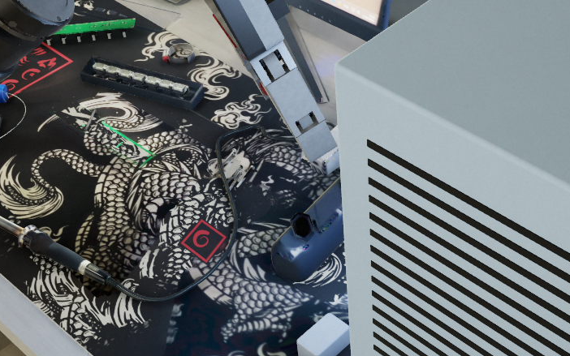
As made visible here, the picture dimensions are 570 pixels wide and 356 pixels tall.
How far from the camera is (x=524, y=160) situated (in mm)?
454

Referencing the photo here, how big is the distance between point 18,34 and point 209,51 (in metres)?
0.652

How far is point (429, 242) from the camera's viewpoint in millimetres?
544

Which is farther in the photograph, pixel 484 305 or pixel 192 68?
pixel 192 68

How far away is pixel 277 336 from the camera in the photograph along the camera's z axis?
0.929 meters

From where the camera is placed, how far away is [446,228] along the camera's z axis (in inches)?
20.58

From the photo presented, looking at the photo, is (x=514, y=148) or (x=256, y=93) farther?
(x=256, y=93)

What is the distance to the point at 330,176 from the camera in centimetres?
108.8

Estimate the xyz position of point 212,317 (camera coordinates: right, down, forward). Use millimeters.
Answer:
(-71, 136, 953)

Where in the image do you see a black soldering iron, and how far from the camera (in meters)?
[30, 239], 1.023 meters

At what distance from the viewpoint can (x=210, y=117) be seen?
3.874 feet

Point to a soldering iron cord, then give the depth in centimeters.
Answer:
(195, 284), 98.0 centimeters

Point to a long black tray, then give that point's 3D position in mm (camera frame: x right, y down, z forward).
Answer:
[160,91], at (-154, -107, 1223)

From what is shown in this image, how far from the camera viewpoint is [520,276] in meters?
0.499

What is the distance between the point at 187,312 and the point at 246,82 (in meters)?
0.369

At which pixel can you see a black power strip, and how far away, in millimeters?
(295, 259), 955 millimeters

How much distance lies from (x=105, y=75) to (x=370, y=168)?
77.0 centimetres

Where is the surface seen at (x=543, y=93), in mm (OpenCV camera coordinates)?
(130, -42, 489)

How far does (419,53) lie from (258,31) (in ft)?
1.330

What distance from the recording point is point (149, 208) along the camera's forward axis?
3.525ft

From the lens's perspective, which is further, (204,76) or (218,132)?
(204,76)

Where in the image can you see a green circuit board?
(109, 27)
